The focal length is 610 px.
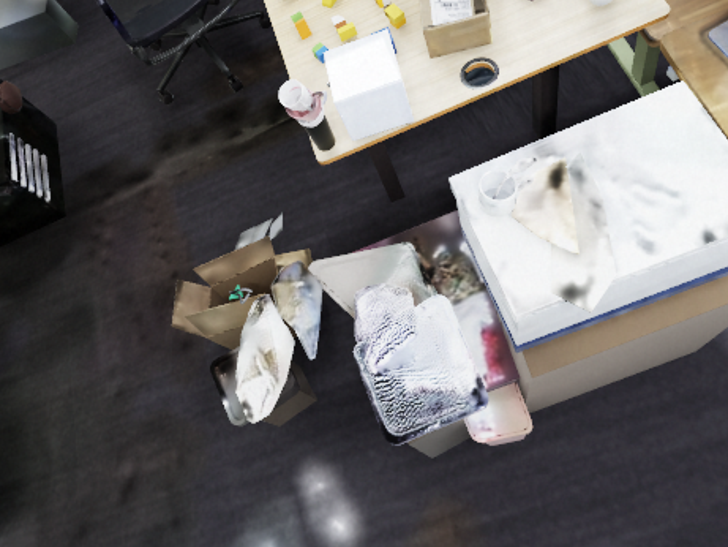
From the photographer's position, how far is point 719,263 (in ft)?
4.291

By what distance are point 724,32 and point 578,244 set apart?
760 millimetres

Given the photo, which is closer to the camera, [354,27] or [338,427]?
[354,27]

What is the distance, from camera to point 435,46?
5.059 feet

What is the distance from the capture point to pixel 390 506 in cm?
205.1

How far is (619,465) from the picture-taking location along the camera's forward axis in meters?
1.939

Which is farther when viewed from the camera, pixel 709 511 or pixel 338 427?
pixel 338 427

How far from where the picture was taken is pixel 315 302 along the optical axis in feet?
6.124

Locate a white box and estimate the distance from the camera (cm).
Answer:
(354, 90), 140.3 cm

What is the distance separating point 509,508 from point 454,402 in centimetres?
60.4

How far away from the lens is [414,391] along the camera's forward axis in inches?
63.09

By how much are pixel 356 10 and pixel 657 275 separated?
3.485 ft

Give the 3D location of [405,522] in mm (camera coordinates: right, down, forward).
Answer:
(128, 800, 2025)

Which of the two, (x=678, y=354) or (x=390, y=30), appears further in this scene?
(x=678, y=354)

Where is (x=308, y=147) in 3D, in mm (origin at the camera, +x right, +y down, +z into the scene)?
(-243, -547, 2640)

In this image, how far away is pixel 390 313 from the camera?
1.660 metres

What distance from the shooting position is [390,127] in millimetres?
1530

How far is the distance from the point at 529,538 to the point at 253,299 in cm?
112.1
